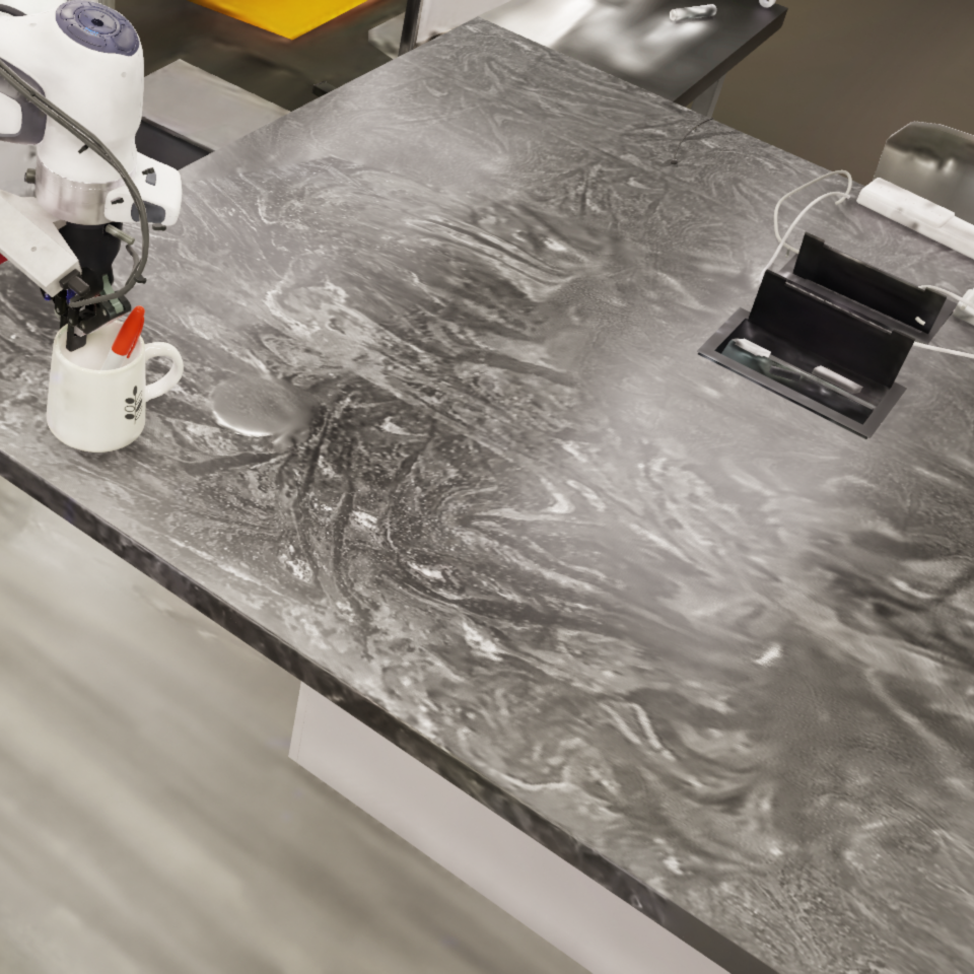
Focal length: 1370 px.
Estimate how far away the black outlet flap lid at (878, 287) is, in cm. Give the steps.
True size ≈ 19.2 cm
Edge pixels: (798, 251), (937, 315)
Size in the image = √((937 - 798)² + (315 - 251)²) = 153 px
Distance from the camera = focal length × true size / size in the image = 1370 × 19.2 / 153 = 171.9 cm
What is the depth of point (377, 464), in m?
1.48
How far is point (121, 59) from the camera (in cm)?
113.0
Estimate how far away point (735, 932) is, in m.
1.12
